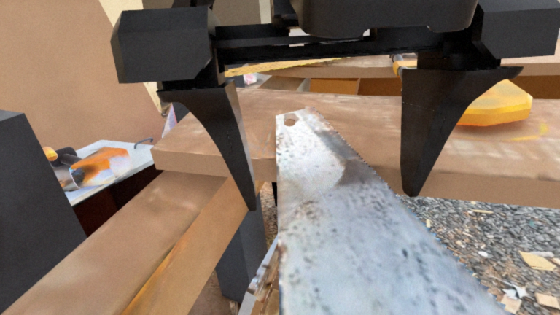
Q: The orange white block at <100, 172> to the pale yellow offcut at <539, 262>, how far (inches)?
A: about 62.6 inches
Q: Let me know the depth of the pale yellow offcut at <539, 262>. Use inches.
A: about 47.0 inches
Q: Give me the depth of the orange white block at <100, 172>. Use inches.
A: about 34.9 inches
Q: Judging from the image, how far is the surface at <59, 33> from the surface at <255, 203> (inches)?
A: about 73.4 inches
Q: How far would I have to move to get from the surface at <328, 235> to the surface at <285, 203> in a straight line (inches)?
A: about 1.4 inches
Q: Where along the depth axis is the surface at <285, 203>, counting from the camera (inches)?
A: about 6.8 inches
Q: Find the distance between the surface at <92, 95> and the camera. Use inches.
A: about 66.0 inches
